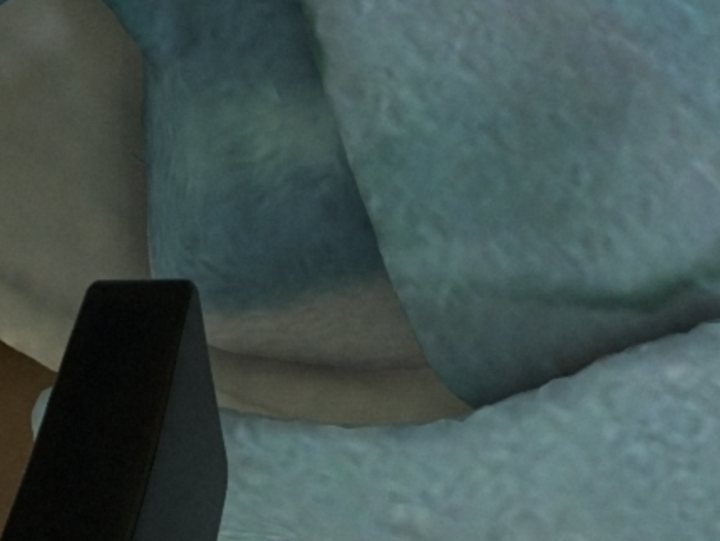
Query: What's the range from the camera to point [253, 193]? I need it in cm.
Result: 21.2
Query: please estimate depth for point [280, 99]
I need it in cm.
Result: 21.5
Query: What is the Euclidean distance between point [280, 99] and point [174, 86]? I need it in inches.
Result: 0.7
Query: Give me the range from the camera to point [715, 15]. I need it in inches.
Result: 6.6
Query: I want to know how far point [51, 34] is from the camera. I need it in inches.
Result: 9.8
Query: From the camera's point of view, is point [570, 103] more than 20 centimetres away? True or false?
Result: false
